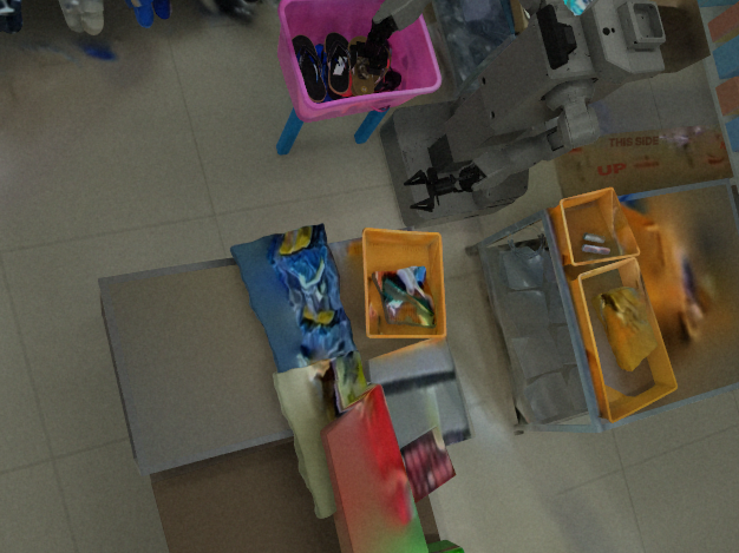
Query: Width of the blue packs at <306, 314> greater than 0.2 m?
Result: Yes
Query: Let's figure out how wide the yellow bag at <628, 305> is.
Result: About 0.31 m
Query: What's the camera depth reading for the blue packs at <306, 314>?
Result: About 2.46 m
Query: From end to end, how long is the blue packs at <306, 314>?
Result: About 0.43 m
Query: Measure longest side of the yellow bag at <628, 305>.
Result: About 0.56 m
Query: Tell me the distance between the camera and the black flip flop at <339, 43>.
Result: About 2.89 m
